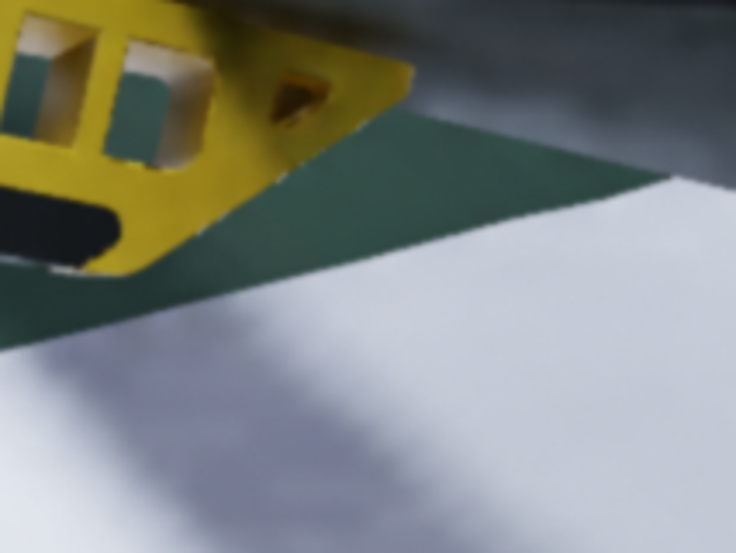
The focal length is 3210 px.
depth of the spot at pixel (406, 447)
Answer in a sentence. It's 61.6 centimeters away.
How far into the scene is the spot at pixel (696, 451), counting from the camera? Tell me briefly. 62.0 centimeters.
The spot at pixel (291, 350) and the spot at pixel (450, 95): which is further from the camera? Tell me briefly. The spot at pixel (291, 350), by depth.
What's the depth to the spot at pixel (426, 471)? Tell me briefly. About 60.9 centimeters.
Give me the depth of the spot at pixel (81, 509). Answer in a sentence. That's 59.2 centimeters.
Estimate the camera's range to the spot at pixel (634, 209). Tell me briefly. 70.3 centimeters from the camera.
